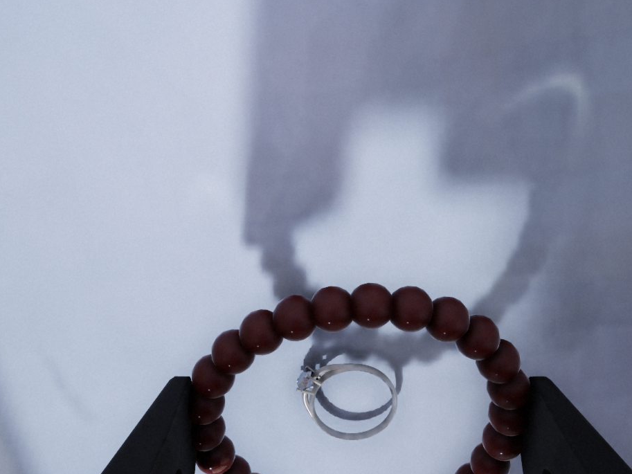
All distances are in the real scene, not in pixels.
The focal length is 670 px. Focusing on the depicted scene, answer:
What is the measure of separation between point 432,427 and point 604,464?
6.8cm

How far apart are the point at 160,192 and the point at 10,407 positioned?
2.53 inches

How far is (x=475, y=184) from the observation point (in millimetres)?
136

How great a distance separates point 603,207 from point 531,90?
3.0cm

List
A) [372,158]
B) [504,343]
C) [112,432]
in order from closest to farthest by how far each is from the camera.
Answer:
[504,343] < [372,158] < [112,432]

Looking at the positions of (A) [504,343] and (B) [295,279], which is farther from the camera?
(B) [295,279]

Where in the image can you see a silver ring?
(333, 369)

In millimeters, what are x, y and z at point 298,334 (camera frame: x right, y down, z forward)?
(-3, 15, 106)

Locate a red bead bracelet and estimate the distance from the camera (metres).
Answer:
(409, 304), 0.104 metres

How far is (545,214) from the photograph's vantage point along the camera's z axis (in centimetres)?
13.9

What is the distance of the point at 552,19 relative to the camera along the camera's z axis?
124 millimetres

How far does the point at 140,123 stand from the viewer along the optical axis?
0.131 m

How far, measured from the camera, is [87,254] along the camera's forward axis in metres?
0.141

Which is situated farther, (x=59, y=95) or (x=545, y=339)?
(x=545, y=339)

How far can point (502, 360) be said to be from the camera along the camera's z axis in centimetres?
11.0

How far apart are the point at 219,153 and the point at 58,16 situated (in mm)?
38

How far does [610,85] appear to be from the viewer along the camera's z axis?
0.422 ft

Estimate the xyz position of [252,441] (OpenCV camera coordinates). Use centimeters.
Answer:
(-1.5, 4.8, 15.9)

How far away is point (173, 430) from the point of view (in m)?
0.105
